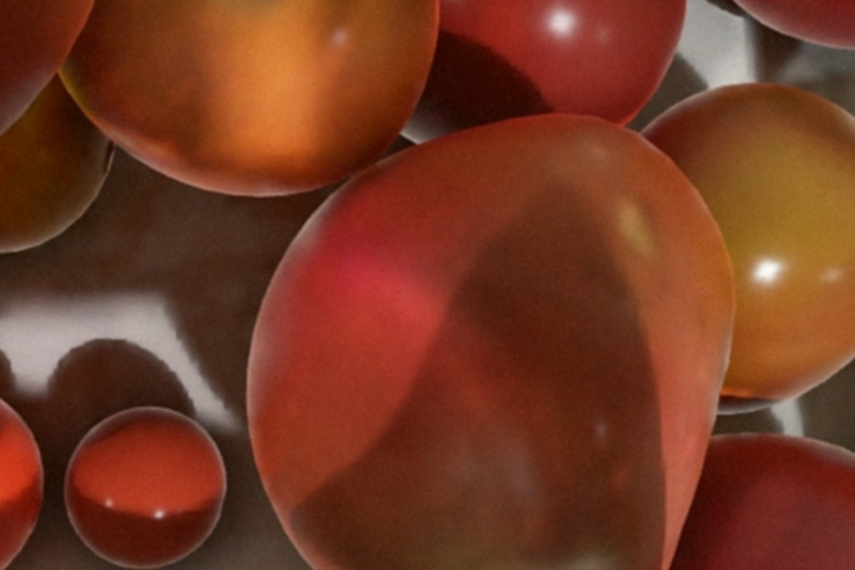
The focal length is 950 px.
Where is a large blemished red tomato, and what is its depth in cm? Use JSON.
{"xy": [417, 409], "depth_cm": 12.1}
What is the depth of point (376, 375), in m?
0.12
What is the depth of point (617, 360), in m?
0.11
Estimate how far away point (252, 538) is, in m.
0.20
